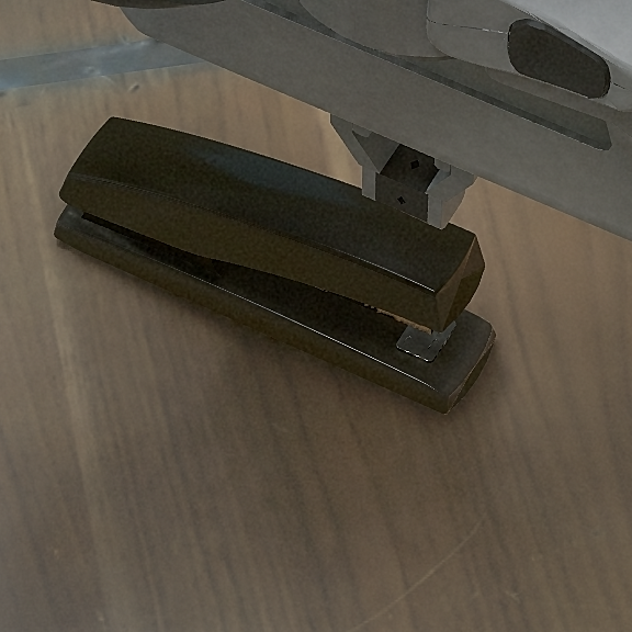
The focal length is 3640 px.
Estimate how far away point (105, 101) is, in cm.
131.2
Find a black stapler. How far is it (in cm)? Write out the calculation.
Position in the image: (340, 284)
Edge pixels: (80, 154), (494, 339)
Size in the image = √((494 - 80)² + (339 - 154)²) = 453 px
Actual size ≈ 15.5 cm
Distance from the camera = focal length · actual size / size in the image = 3640 · 15.5 / 453 = 124.5 cm
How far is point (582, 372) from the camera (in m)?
1.244
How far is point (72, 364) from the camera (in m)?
1.243
